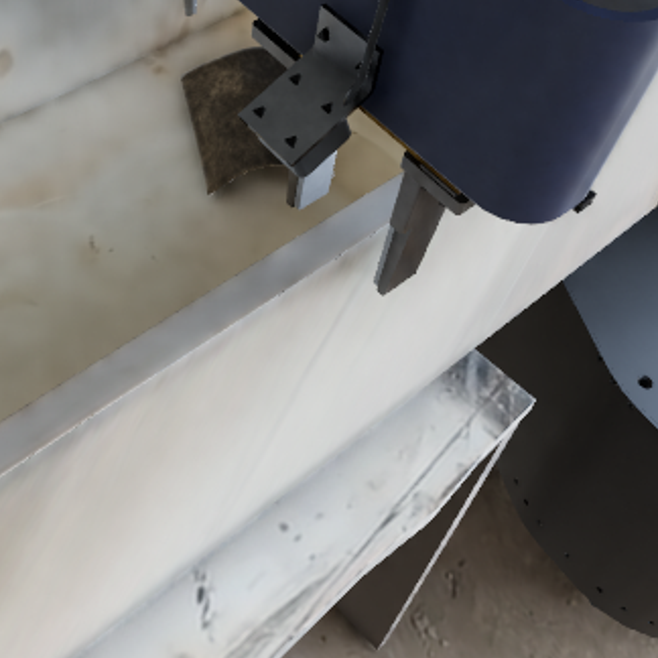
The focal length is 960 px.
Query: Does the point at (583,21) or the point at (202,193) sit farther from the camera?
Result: The farther one is the point at (202,193).
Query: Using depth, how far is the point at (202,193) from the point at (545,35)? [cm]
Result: 46.0 cm or so.
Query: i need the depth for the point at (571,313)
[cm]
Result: About 85.8 cm from the camera.
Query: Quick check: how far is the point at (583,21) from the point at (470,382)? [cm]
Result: I'd say 41.7 cm.
